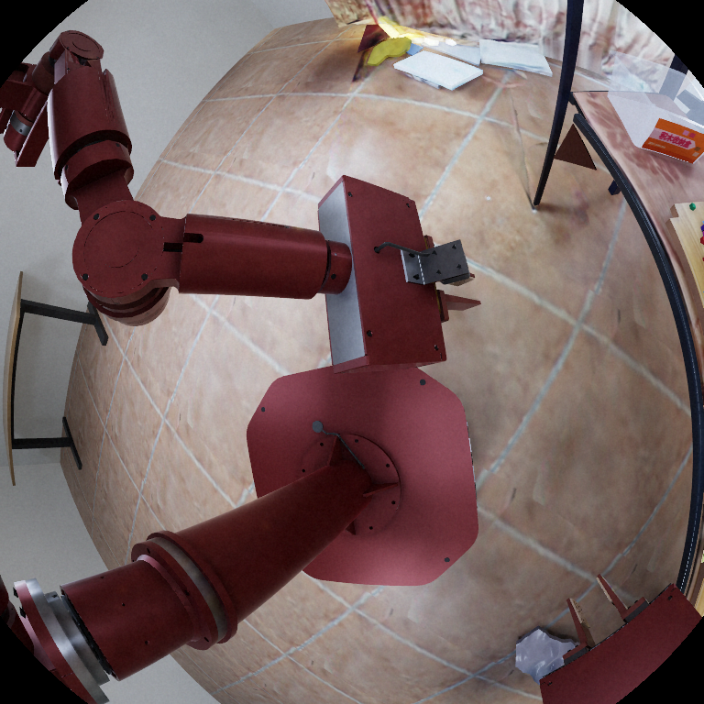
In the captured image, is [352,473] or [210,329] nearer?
[352,473]

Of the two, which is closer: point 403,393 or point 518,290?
point 403,393

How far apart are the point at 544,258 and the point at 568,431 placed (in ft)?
1.642

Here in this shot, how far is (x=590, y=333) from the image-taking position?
0.673 m

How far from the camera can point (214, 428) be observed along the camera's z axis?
1.132m

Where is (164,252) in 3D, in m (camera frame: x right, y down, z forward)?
(-0.100, -0.053, 0.135)

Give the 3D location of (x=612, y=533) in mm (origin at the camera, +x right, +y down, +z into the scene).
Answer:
(795, 555, 558)

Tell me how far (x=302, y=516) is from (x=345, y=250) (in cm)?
35.8

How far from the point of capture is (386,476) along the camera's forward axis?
0.609m

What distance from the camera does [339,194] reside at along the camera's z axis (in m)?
0.202

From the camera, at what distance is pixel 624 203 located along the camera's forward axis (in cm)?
62.9

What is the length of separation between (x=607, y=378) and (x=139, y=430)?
2.076 meters

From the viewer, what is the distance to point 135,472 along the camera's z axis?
1380 millimetres

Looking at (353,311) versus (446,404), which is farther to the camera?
(446,404)

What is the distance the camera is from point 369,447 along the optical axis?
630mm

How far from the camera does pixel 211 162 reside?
1392 millimetres

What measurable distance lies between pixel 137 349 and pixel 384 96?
5.971ft

